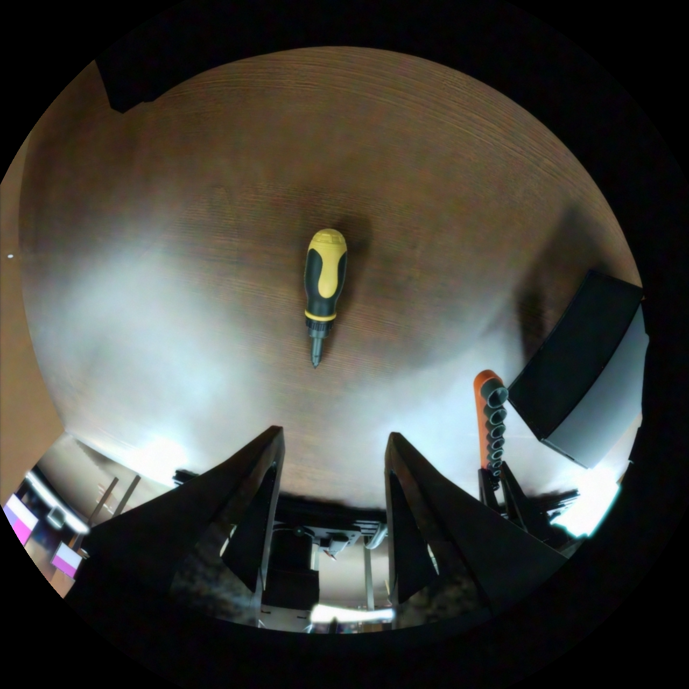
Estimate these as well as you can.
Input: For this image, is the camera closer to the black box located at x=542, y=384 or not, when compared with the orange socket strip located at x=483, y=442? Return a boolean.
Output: false
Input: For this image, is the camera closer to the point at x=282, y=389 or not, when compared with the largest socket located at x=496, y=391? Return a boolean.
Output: false
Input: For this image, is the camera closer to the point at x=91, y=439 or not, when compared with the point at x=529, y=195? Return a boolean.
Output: false
